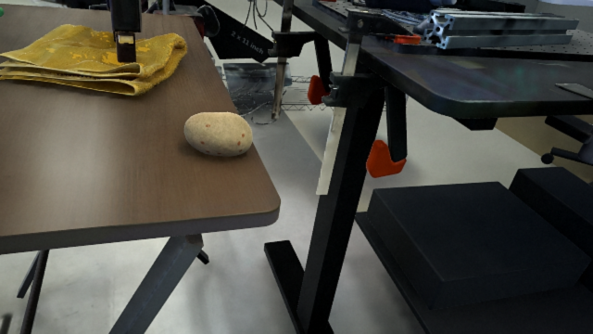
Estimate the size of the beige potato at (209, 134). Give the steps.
True size ≈ 6.0 cm
Endpoints: (184, 134), (251, 134)
Size in the image = 251 - 184 = 67 px
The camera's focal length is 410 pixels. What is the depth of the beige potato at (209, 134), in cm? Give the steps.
Distance from the camera = focal length · true size / size in the image = 410 · 6.0 / 67 = 36.7 cm
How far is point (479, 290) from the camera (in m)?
0.975
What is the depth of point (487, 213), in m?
1.162
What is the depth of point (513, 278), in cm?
99.0
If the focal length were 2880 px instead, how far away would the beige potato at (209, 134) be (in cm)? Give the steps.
Distance from the camera = focal length · true size / size in the image = 2880 · 6.0 / 67 = 257.9 cm
